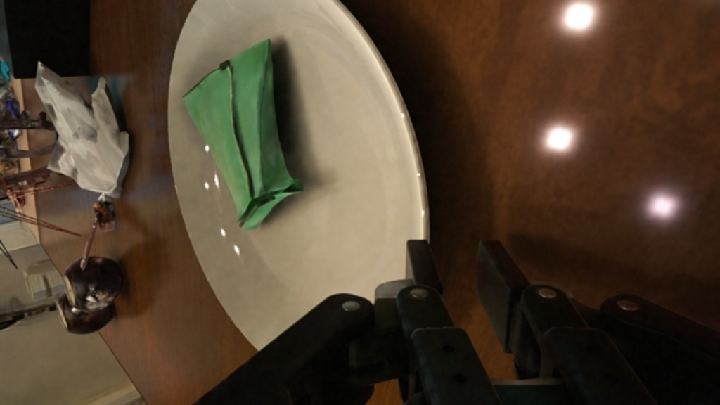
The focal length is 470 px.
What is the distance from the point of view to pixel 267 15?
24.5 cm

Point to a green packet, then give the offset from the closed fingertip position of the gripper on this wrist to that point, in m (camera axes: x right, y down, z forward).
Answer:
(255, 180), offset (-0.086, -0.034, 0.073)

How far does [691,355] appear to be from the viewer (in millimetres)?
104

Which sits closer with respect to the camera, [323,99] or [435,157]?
[435,157]

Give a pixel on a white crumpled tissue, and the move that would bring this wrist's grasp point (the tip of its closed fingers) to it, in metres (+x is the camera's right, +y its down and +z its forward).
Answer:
(86, 134), offset (-0.297, -0.088, 0.286)

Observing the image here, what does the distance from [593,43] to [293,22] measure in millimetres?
142

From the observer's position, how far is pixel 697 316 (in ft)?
0.483

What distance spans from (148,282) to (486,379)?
0.499m

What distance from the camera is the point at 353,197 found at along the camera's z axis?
0.239 m

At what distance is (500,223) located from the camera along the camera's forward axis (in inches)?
7.45

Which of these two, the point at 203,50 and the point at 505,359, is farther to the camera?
the point at 203,50

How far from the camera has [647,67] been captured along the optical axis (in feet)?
0.465

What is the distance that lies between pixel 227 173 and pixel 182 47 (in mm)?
82

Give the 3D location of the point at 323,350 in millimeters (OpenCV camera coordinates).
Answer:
(-8, 32, 104)

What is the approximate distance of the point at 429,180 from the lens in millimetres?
210

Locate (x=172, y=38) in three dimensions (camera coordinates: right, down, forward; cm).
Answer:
(-13.8, -12.1, 34.8)

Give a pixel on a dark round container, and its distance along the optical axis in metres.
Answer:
[104, 275], 0.541 metres

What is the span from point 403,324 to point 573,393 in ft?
0.131

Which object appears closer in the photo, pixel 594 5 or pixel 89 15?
pixel 594 5

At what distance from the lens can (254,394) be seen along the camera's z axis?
89 millimetres
